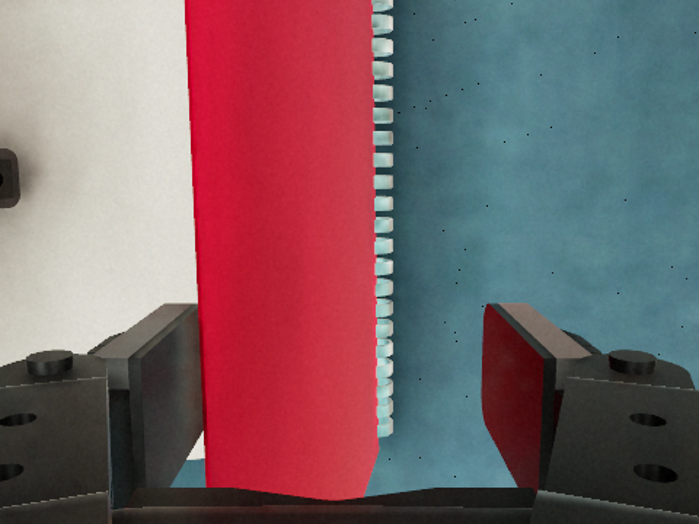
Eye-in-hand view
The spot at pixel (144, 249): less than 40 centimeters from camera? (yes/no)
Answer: Yes
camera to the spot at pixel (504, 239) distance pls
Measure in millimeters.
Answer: Approximately 282 millimeters
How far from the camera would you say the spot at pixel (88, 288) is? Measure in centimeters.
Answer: Approximately 27.2 centimeters
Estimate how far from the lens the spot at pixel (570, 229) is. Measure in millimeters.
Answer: Approximately 282 millimeters
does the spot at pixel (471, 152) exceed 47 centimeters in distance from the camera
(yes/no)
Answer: No
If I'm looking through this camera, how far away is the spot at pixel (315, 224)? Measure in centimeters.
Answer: Approximately 17.8 centimeters
